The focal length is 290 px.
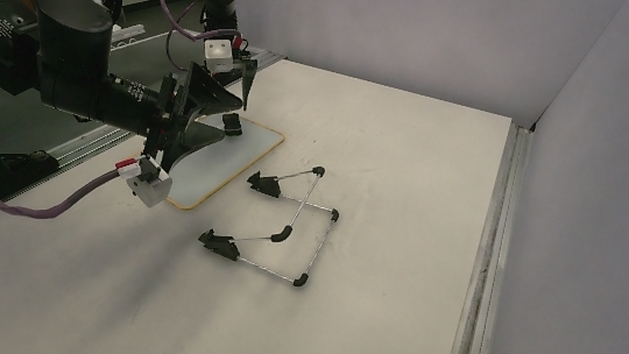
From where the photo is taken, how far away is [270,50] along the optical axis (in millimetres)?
1112

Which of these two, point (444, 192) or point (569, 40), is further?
point (569, 40)

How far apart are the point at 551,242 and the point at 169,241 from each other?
1.680 ft

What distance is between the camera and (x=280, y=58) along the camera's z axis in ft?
3.493

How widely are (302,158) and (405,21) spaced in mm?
526

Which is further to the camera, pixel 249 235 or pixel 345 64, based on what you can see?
pixel 345 64

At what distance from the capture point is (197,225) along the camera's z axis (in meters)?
0.448

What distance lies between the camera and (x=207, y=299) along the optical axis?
355 millimetres

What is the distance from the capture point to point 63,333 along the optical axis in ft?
0.957

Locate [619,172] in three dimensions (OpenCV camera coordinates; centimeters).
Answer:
(30.6, 0.0, 35.9)

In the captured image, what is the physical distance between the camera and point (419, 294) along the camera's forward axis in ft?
1.348

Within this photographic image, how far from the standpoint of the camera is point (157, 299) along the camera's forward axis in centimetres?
34.3

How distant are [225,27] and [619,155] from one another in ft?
1.854

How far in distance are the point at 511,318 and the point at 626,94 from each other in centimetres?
32.1

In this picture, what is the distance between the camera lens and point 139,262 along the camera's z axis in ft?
1.247

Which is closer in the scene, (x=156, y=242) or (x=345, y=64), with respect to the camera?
(x=156, y=242)

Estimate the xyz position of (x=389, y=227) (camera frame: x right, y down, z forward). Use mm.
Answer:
(115, 87, 499)
